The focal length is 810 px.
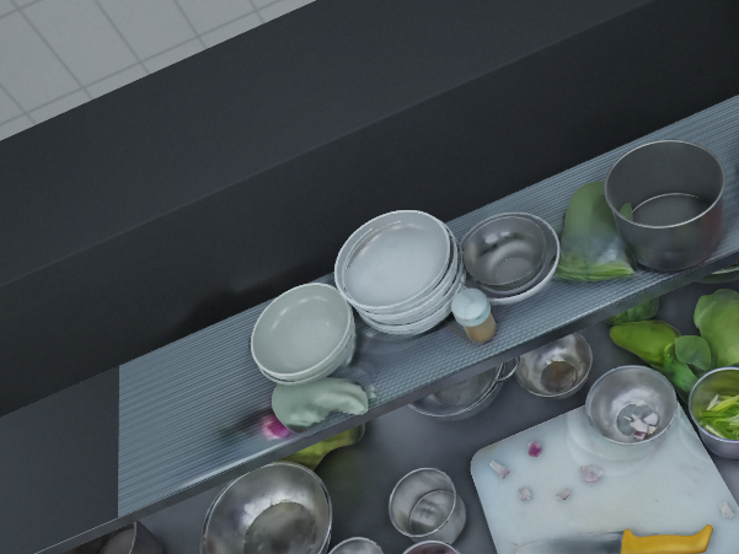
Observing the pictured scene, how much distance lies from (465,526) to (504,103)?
51.31 inches

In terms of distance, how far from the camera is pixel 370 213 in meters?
2.537

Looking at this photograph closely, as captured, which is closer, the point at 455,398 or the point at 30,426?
the point at 30,426

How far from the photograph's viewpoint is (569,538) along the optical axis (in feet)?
4.424

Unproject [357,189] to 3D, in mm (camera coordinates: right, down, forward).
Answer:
(-36, -267, 2458)

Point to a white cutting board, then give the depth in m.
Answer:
(668, 475), 1.354 m

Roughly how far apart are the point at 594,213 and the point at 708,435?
0.429 meters

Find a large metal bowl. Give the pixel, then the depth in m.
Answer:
(274, 501), 1.606 m

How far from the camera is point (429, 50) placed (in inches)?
94.47

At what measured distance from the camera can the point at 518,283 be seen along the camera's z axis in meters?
1.155

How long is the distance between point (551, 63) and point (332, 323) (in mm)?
1331

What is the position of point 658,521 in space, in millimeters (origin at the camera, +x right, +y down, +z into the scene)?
(474, 400, 1318)

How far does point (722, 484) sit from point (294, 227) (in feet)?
5.039

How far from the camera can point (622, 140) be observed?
99.46 inches

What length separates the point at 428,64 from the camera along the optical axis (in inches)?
92.92

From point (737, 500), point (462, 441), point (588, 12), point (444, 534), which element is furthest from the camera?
point (588, 12)

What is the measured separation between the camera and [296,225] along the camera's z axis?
251.3 centimetres

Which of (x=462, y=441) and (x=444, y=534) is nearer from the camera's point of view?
(x=444, y=534)

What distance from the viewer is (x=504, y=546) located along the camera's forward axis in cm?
139.5
